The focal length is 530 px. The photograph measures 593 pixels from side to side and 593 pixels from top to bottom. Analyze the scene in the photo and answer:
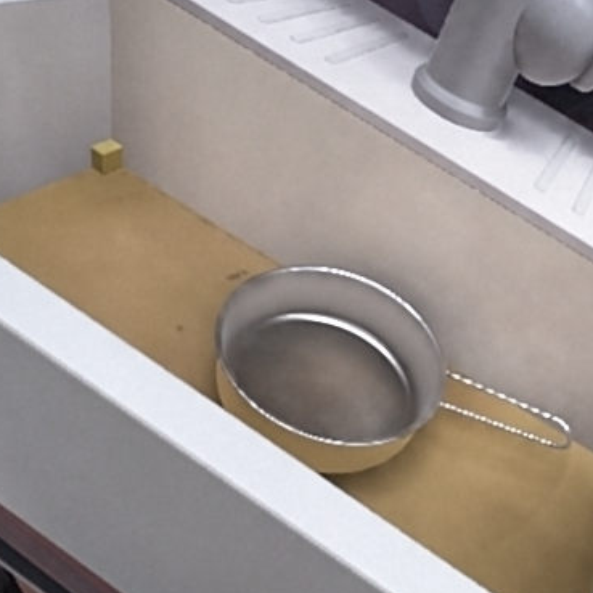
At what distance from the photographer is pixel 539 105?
0.31 metres

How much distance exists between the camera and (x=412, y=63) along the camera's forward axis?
0.29m

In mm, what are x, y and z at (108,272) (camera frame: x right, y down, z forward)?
(-89, -9, 276)

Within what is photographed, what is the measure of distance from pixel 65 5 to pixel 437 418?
0.25 m

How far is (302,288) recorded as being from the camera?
266mm

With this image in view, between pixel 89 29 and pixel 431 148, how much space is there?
0.578 ft

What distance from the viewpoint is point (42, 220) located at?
29.4cm

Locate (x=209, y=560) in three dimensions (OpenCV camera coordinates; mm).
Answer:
(-26, 79, 151)

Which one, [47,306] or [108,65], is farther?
[108,65]

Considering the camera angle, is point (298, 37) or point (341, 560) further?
point (298, 37)

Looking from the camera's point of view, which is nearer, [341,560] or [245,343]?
[341,560]

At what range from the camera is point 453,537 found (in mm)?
201

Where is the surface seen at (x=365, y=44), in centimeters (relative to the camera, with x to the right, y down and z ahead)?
(3.8, -12.4, 28.9)

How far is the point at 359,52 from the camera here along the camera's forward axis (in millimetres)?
279

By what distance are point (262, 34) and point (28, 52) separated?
103 millimetres

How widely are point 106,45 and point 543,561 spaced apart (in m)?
0.32

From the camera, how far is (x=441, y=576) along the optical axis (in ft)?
0.36

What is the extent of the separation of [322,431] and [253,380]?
0.130 ft

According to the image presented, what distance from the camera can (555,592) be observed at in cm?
19.0

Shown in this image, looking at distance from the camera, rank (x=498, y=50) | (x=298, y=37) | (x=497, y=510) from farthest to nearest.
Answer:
1. (x=298, y=37)
2. (x=498, y=50)
3. (x=497, y=510)

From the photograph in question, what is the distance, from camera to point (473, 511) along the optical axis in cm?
21.1

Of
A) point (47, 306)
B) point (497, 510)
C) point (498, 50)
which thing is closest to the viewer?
point (47, 306)

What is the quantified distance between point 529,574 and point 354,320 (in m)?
0.15
